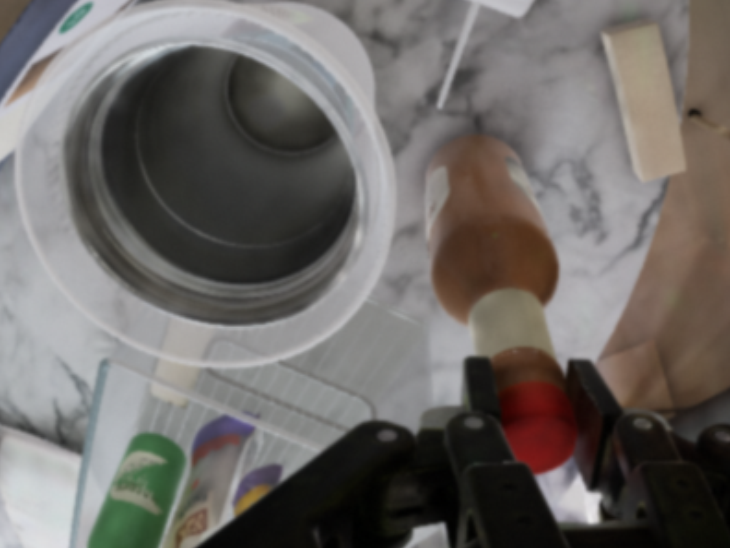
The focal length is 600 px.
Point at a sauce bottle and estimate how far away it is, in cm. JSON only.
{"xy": [470, 196], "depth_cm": 22.4}
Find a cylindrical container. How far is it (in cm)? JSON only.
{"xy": [247, 157], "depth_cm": 26.8}
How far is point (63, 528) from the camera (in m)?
0.483
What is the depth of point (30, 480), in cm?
44.2
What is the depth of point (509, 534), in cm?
8.4
